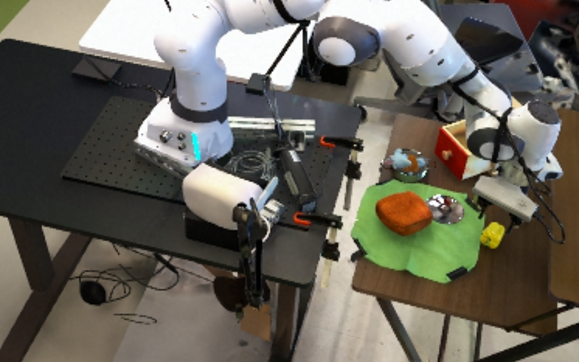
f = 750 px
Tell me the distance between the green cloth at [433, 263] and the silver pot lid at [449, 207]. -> They're about 18 cm apart.
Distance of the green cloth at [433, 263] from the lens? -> Looks like 173 cm.
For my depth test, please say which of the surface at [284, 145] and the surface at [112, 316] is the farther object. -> My answer is the surface at [112, 316].
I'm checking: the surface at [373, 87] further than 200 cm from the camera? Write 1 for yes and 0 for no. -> 1
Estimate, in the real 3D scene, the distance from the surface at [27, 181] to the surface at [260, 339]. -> Somewhere around 95 cm.
